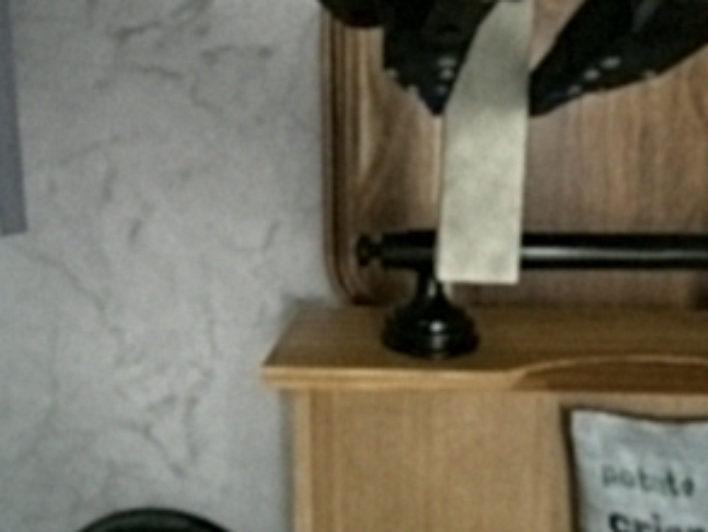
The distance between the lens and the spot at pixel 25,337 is 37.3 centimeters.
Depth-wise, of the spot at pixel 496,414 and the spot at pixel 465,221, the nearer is the spot at pixel 465,221.
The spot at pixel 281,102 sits 31.5 centimeters from the camera.
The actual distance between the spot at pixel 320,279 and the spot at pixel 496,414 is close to 15.0 centimeters.
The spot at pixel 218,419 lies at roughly 37.5 centimeters from the camera.
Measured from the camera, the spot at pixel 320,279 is 34.3 centimeters away.
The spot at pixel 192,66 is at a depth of 31.4 centimeters.
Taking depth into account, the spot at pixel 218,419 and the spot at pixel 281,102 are 24.6 centimeters apart.
